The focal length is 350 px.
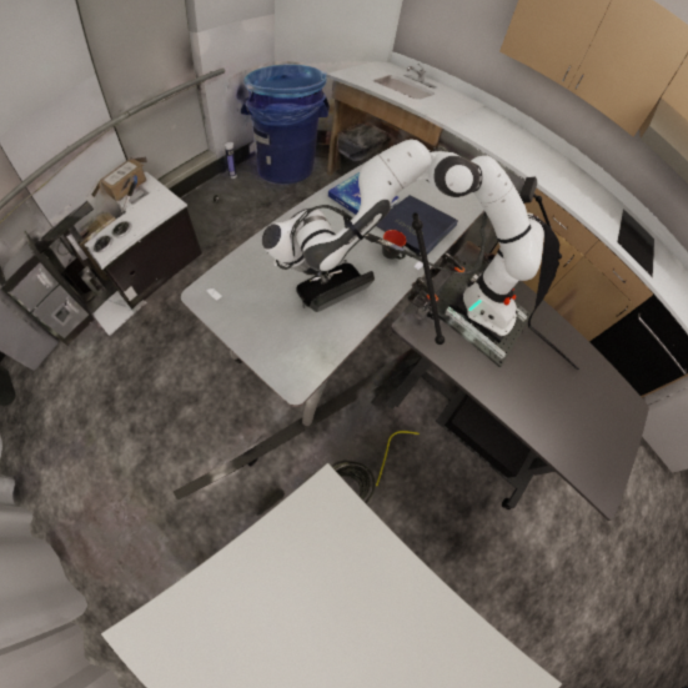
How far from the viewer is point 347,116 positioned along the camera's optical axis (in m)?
2.21

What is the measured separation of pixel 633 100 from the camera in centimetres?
98.8

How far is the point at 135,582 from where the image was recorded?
4.161ft

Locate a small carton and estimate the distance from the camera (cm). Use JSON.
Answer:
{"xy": [120, 185], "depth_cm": 164.7}

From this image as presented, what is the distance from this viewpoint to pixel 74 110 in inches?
46.38

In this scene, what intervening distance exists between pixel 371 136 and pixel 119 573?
3.42 meters

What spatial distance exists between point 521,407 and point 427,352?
15.74 inches

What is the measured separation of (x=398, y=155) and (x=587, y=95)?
150.7 cm

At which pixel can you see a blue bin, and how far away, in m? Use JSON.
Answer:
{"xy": [297, 89], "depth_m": 1.734}

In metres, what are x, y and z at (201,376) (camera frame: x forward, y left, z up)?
(1.801, 0.791, -0.178)

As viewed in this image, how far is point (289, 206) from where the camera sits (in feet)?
7.89

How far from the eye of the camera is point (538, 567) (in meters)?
1.50

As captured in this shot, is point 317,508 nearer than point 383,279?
Yes

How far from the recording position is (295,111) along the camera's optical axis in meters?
1.89

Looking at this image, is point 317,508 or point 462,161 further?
point 317,508

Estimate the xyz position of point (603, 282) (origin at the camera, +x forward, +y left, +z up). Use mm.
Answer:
(1596, -1514, 365)

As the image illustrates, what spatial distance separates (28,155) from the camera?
1.11 meters

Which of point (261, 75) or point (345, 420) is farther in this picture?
point (261, 75)

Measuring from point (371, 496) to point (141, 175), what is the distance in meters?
2.32
